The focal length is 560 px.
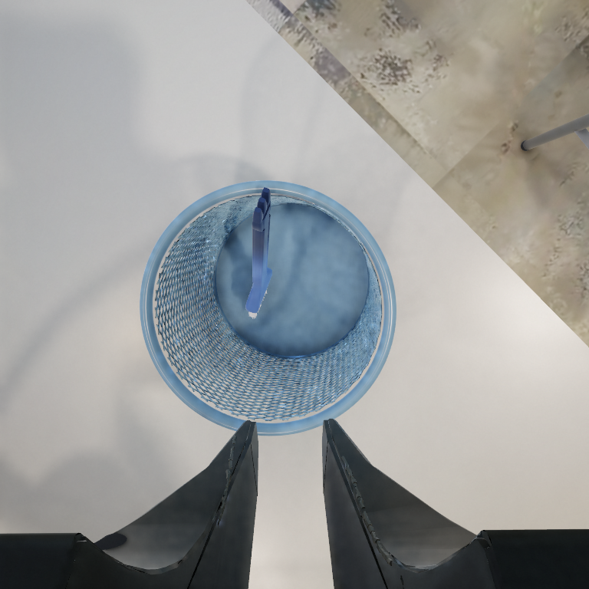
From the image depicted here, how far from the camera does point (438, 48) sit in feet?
4.090

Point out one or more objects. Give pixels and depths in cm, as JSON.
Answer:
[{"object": "blue mesh cup", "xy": [324, 269], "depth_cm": 28.1}, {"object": "blue brush", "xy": [266, 274], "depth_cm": 25.1}]

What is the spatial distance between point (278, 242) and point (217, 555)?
0.206 m

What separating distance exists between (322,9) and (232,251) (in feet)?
3.800

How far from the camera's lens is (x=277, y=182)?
0.184 m

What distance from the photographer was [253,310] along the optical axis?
0.258 metres

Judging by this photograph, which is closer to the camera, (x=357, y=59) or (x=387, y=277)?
(x=387, y=277)

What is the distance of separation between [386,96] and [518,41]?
306 millimetres

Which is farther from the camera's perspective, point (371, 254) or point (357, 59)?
point (357, 59)

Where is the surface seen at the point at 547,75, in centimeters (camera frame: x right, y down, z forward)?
(56.1, -48.4, 123.4)

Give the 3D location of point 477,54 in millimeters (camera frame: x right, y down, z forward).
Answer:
(407, -533, 1241)

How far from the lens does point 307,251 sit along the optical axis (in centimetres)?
28.0

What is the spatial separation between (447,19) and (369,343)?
1241 millimetres

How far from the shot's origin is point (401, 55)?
1256mm

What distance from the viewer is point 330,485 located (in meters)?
0.123

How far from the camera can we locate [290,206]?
278 millimetres

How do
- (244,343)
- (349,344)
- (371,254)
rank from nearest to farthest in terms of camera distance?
(371,254) → (349,344) → (244,343)

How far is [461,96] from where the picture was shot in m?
1.256
